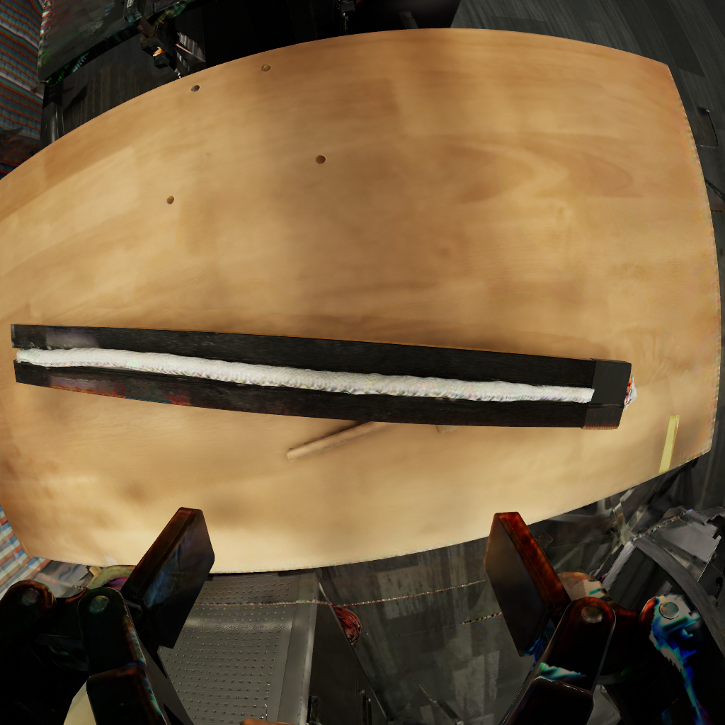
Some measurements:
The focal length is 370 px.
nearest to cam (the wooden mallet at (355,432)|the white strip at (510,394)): the white strip
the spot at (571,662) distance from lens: 0.042 metres
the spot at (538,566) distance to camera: 0.071 metres
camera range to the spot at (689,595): 0.513 metres
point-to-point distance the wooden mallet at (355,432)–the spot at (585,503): 0.322 metres
